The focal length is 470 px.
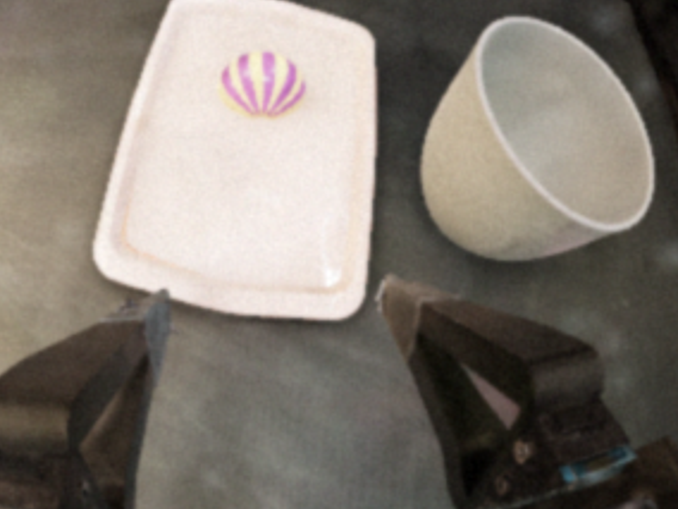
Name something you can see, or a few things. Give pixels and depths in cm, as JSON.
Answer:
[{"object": "grey rounded container", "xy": [552, 180], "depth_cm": 30.2}, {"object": "pale pink tray", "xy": [213, 240], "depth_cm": 25.2}]

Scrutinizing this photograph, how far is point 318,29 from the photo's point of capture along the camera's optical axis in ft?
1.033

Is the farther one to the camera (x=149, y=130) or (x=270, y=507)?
(x=149, y=130)

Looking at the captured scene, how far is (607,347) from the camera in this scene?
0.320 metres

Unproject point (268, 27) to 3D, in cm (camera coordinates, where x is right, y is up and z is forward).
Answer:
(-4.5, 16.1, 30.7)

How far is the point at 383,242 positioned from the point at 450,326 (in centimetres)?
17.2

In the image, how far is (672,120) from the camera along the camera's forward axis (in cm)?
44.8

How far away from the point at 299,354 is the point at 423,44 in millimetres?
257

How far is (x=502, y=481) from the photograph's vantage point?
0.298 ft

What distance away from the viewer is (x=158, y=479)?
21.0 centimetres

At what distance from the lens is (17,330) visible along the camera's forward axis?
207mm

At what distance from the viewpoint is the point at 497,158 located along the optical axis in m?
0.198

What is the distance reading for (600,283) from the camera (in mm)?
335

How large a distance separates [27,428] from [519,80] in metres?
0.304

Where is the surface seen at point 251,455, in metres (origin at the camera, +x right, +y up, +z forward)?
(-0.042, -0.105, 0.229)

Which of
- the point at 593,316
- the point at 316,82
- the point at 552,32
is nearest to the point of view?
the point at 552,32

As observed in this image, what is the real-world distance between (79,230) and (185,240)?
6.0 cm

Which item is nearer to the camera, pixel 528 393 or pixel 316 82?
pixel 528 393
